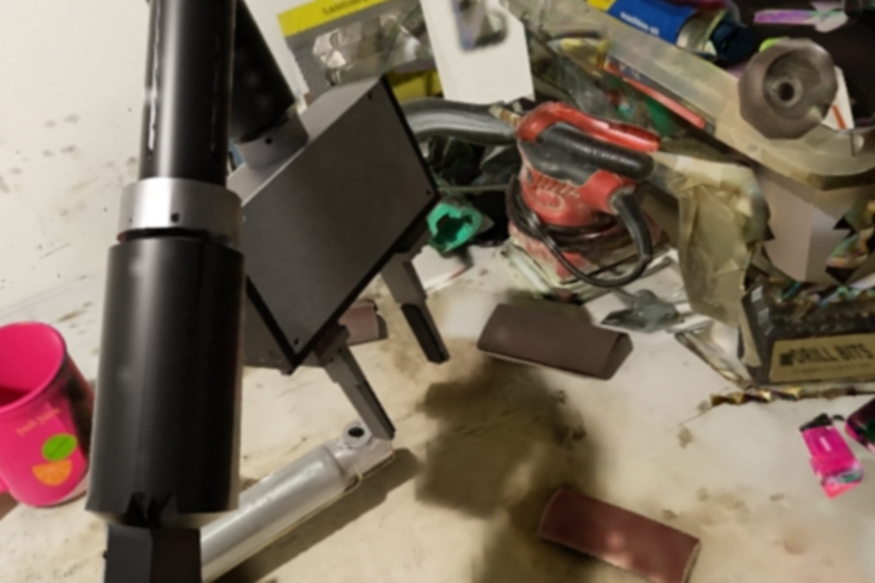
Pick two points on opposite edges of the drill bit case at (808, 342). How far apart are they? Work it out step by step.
Real span ~ 6.9 cm
Opposite edges: (808, 282), (808, 383)
Apparent span = 383 - 282 = 101 px
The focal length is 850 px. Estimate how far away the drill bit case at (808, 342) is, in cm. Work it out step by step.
Distance = focal length * real span / apparent span = 850 * 6.9 / 101 = 58.1 cm
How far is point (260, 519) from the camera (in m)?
0.541
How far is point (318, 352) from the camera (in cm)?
43.0
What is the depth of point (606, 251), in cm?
69.6
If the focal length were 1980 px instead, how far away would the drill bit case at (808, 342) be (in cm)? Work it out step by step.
Distance = focal length * real span / apparent span = 1980 * 6.9 / 101 = 135.3 cm
